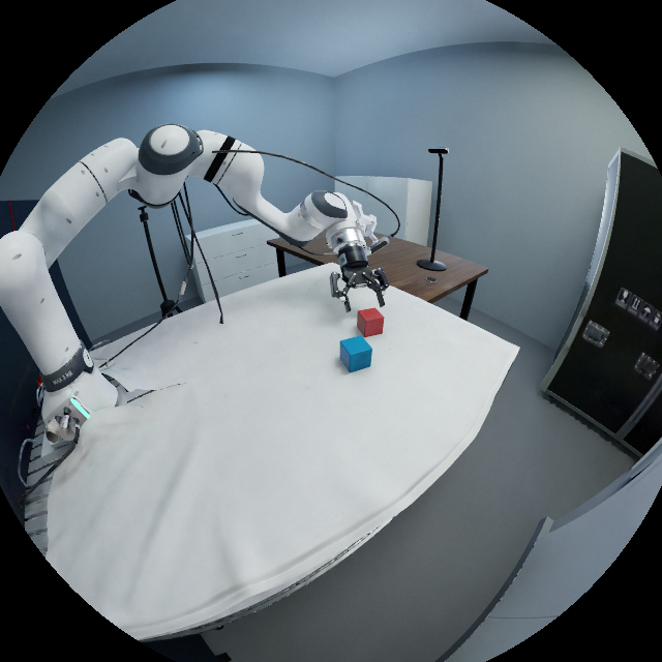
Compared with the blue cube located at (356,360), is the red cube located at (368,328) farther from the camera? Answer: Yes
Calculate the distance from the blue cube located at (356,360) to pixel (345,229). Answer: 0.342 m
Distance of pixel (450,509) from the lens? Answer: 0.810 m
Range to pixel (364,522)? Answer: 0.254 m
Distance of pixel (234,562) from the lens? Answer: 0.198 m
